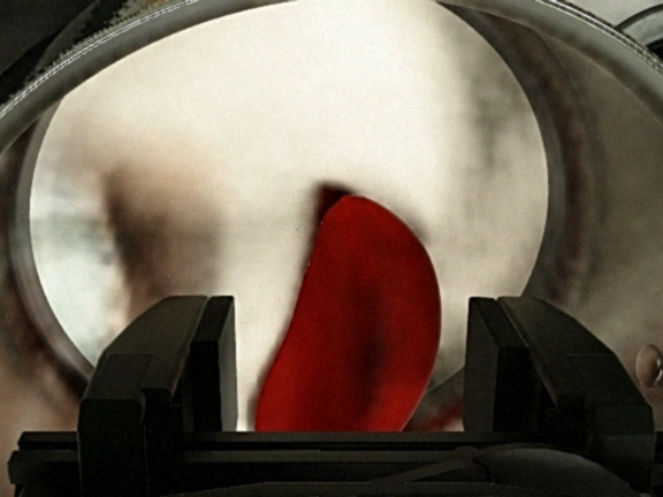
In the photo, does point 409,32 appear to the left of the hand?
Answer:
no
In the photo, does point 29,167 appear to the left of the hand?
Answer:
yes
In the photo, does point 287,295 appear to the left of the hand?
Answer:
yes
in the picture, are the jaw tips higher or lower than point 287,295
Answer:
lower
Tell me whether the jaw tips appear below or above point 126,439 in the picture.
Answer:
above
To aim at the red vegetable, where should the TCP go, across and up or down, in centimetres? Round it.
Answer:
right 0 centimeters, then up 1 centimeter
